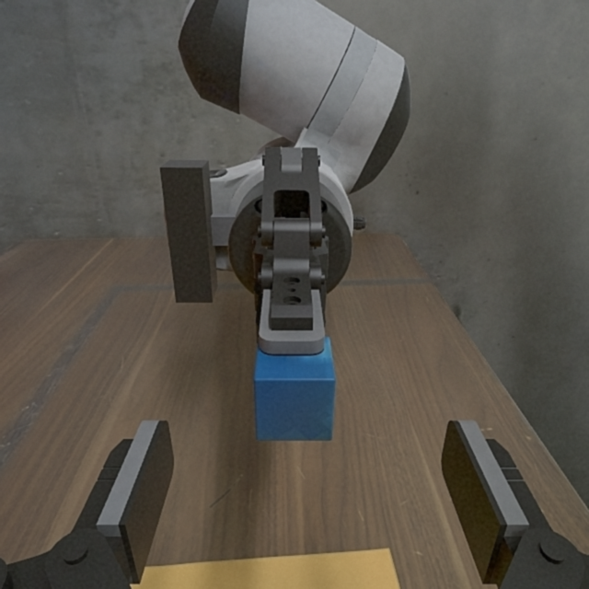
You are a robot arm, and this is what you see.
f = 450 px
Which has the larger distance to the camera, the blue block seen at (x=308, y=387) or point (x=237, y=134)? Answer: point (x=237, y=134)
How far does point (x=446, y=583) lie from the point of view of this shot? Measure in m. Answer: around 0.294 m
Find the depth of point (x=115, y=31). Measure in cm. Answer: around 74.5 cm
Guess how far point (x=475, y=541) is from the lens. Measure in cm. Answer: around 11.7 cm
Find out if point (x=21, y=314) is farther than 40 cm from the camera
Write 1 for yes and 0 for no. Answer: 1
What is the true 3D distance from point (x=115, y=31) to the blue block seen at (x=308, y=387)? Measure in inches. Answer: around 32.2 in
